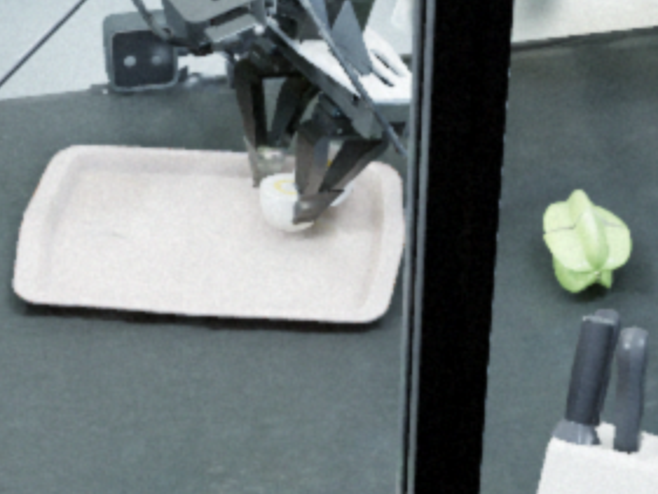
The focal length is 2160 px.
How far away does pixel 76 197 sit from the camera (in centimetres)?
132.7

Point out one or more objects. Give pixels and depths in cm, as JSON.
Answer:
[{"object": "pale pink tray", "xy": [120, 216], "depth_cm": 131.2}, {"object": "white egg", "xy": [272, 207], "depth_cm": 128.1}]

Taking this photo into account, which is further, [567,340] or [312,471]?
[567,340]

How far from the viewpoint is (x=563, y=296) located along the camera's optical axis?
1.26 m

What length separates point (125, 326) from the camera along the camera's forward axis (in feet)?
4.07

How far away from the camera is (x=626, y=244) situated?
49.18 inches

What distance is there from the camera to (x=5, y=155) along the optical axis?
1365 millimetres

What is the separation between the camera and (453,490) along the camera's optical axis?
0.62 meters

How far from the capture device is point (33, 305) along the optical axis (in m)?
1.25

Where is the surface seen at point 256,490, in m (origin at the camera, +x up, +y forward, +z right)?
(-0.128, 1.139, -0.038)

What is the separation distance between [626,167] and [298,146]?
0.779 ft

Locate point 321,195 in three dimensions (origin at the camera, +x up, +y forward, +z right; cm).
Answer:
(3.0, 126.0, -0.4)

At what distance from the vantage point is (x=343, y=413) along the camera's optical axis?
46.63 inches

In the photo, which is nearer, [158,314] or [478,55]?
[478,55]

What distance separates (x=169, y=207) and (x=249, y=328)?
4.70 inches

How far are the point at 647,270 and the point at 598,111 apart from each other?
0.16 m

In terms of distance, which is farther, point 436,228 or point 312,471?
point 312,471

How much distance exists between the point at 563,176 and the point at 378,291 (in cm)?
17.1
